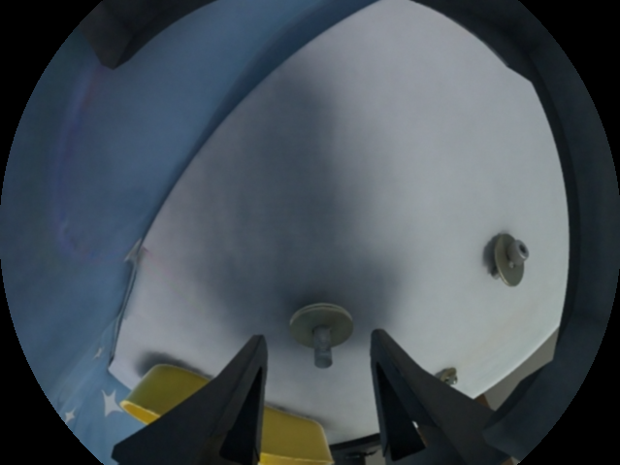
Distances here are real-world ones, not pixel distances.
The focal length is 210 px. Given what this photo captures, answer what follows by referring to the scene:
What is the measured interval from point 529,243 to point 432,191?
4.16 inches

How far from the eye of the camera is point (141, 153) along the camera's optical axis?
1.92 inches

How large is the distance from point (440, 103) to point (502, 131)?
0.043m

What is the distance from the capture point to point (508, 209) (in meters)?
0.087

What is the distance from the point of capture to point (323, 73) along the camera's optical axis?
6.6 cm

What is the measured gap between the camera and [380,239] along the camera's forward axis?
94 millimetres

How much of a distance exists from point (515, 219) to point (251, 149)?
15.3cm

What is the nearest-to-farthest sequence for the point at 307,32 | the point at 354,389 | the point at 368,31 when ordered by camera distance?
the point at 368,31, the point at 307,32, the point at 354,389

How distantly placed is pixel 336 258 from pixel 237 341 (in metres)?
0.089

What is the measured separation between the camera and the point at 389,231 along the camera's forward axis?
93 millimetres

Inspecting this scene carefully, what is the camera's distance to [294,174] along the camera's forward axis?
8.3 cm

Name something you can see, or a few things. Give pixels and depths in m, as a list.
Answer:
- bolt [323,332]: 0.095 m
- washer [342,328]: 0.099 m

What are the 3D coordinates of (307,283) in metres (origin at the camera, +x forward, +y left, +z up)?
(0.104, 0.001, -0.025)

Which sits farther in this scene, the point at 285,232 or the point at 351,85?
the point at 285,232

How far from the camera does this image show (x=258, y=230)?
3.65 inches

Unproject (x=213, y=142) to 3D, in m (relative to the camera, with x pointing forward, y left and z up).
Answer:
(0.077, 0.040, 0.037)

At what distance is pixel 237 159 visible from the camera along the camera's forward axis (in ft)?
0.263

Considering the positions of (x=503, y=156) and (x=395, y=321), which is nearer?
(x=503, y=156)
